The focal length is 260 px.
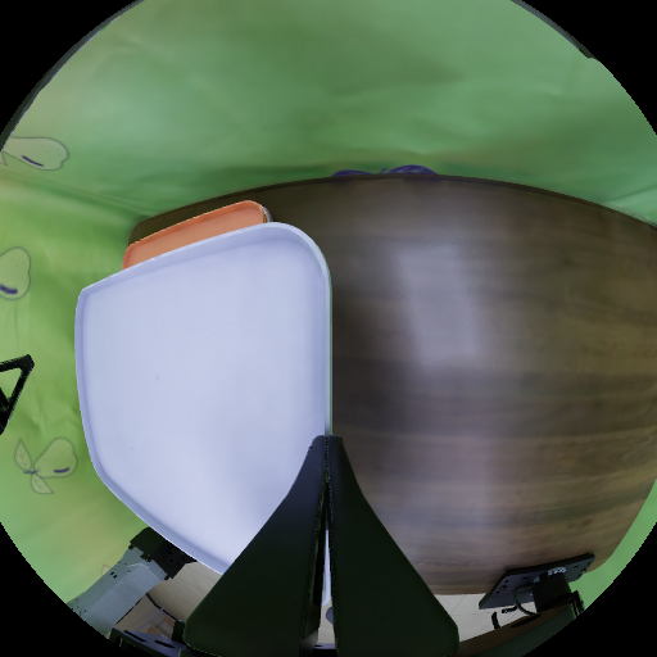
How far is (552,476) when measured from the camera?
0.205m

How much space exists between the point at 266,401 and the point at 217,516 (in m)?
0.100

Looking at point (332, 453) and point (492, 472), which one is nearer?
point (332, 453)

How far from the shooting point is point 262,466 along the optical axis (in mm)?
115

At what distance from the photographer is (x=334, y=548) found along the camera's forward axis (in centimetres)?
4.0

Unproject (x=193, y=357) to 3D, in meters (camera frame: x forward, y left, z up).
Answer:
(0.132, 0.075, -0.016)

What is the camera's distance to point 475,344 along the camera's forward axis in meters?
0.237

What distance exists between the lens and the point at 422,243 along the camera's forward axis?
0.248m

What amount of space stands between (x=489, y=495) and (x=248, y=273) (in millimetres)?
347

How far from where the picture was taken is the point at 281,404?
4.38 inches

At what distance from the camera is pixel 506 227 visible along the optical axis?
21.9 centimetres

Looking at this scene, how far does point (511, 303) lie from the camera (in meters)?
0.223

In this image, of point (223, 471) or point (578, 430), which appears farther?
point (578, 430)

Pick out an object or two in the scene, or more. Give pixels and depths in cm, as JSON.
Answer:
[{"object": "lavender tray", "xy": [189, 353], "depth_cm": 13.3}]

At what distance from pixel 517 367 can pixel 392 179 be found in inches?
9.62

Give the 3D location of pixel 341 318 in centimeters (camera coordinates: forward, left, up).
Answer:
(27.8, -1.4, 1.0)

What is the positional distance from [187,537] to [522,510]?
1.244 feet

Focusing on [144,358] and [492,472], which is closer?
[144,358]
